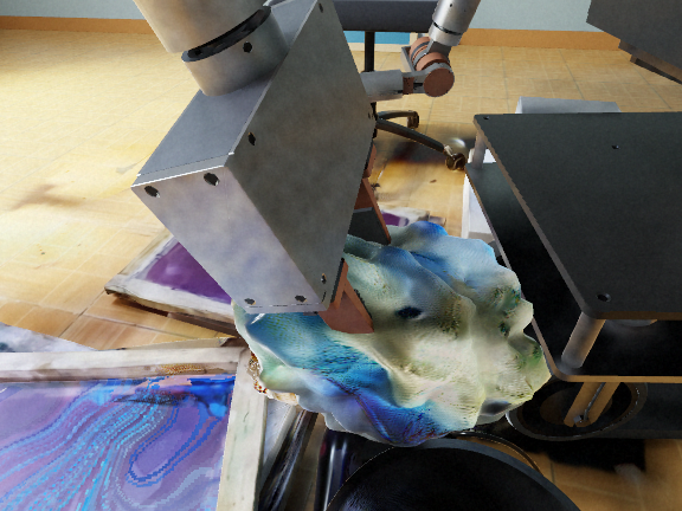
The surface at (x=333, y=460) has a depth from the camera of 59.8 cm.
Of the two, the surface at (x=609, y=508) and the surface at (x=606, y=195), the one nearest the camera is the surface at (x=606, y=195).
Comparing how far the surface at (x=237, y=14) and the surface at (x=109, y=292) are from the camera, the farther is the surface at (x=109, y=292).
